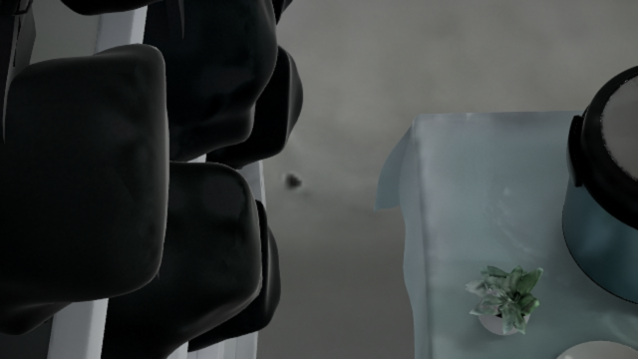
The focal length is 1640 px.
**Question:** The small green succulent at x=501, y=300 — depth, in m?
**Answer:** 2.08 m

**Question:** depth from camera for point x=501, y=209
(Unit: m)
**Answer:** 2.24 m

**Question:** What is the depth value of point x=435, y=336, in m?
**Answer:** 2.12 m

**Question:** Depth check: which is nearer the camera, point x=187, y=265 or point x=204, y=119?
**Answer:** point x=187, y=265

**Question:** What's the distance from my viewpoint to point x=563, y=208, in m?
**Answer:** 2.18 m

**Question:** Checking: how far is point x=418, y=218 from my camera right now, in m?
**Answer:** 2.29 m

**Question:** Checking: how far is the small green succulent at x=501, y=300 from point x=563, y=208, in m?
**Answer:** 0.18 m

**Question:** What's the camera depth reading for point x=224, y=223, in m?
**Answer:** 1.39 m

